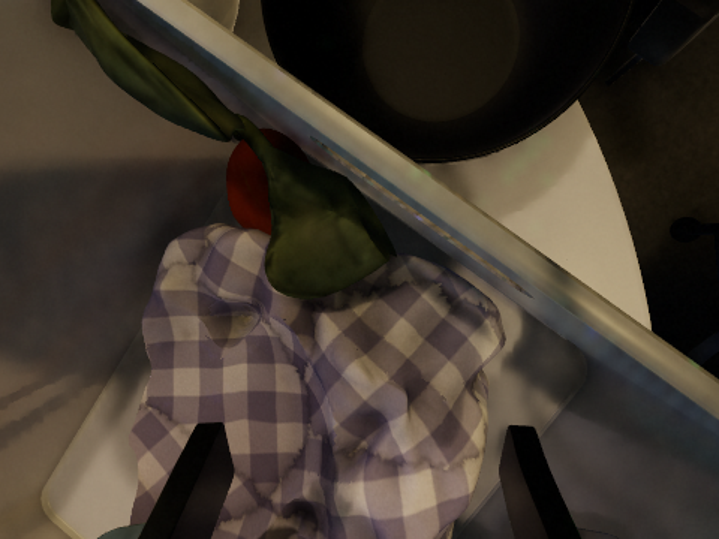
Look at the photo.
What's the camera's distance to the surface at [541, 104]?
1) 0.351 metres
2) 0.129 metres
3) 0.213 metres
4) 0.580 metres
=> 3) 0.213 metres
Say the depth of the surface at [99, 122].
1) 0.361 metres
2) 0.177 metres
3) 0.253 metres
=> 2) 0.177 metres
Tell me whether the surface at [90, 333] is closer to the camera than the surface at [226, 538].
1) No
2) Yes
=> 1) No
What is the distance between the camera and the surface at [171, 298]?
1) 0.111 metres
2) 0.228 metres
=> 2) 0.228 metres
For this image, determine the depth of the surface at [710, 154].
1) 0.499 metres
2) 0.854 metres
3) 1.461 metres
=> 2) 0.854 metres
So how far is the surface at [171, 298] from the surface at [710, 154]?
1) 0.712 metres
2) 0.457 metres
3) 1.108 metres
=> 3) 1.108 metres
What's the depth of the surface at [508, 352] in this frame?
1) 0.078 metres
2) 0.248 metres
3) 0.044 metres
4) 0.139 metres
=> 2) 0.248 metres
